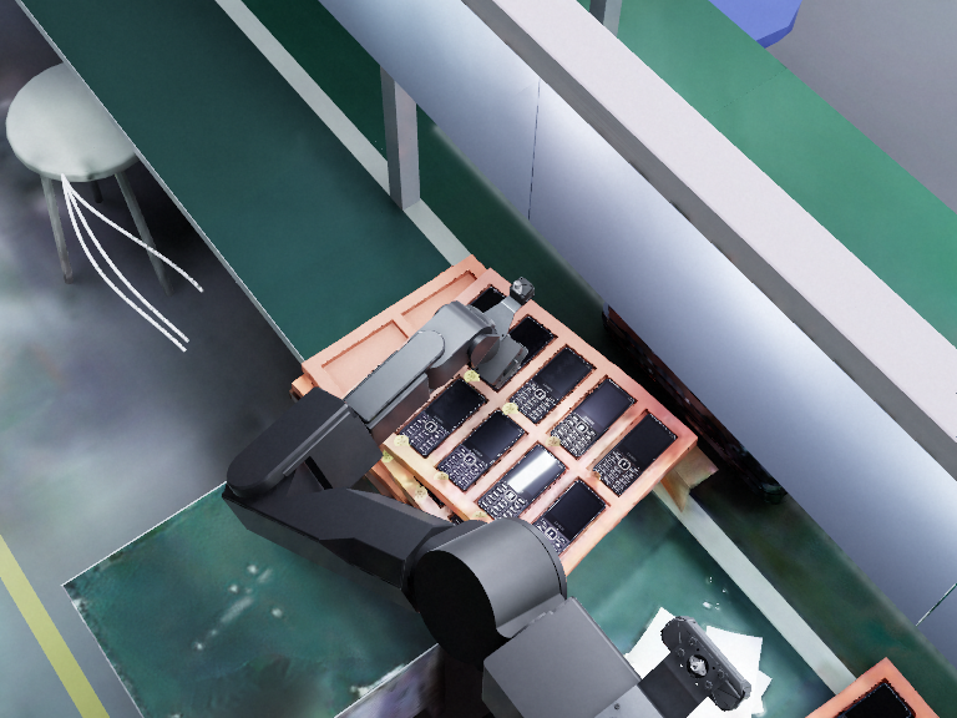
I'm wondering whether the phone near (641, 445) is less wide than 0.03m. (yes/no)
no
